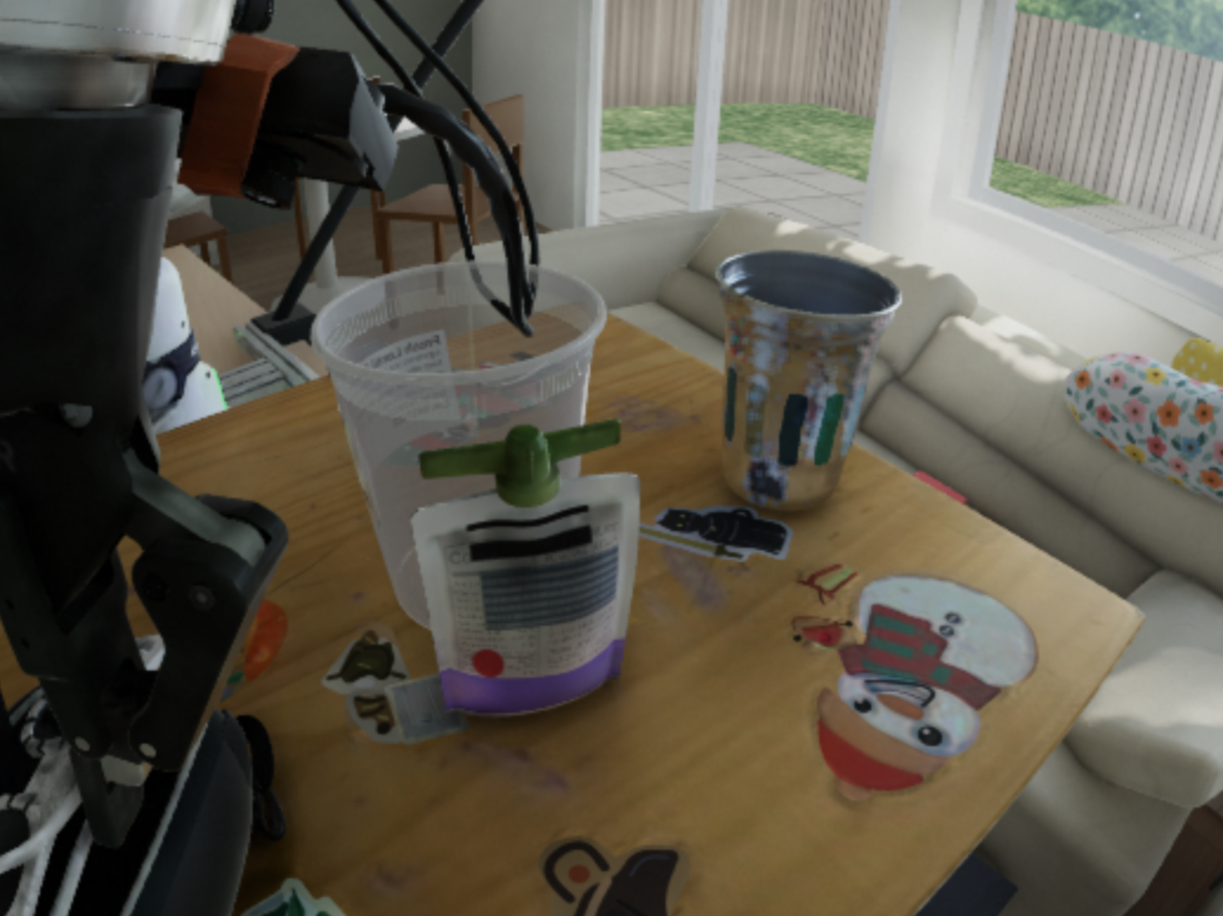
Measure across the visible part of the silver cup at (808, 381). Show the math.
True size ~ 14.4 cm
Edges: (808, 252), (808, 509)
Size in pixels = 509 - 252 = 257 px
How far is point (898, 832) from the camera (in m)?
0.274
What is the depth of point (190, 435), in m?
0.467
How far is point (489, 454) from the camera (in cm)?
23.9
